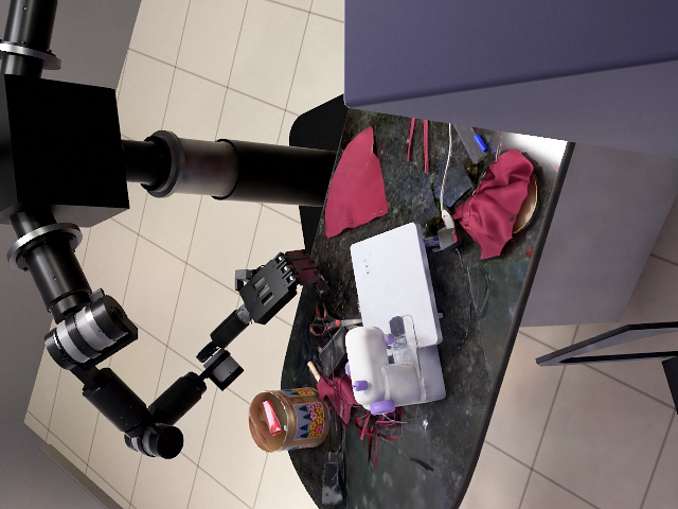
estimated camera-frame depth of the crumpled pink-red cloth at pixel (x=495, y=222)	7.7 ft
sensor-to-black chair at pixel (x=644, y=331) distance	6.9 ft
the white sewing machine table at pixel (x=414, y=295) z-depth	8.0 ft
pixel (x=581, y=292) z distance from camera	9.5 ft
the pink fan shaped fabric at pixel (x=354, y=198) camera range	8.8 ft
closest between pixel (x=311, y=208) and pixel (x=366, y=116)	pixel (x=366, y=116)
